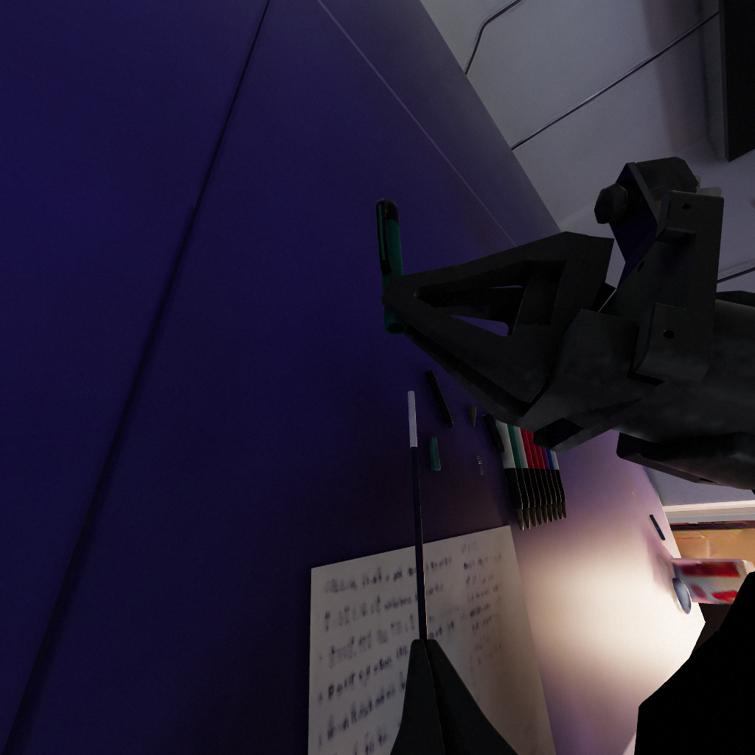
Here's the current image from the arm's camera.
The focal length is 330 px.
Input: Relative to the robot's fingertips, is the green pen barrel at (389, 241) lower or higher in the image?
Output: higher
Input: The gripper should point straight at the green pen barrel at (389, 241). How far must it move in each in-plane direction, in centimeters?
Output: 0.8 to the left, then 14.5 up
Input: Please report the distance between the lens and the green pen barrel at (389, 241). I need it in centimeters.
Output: 16.8
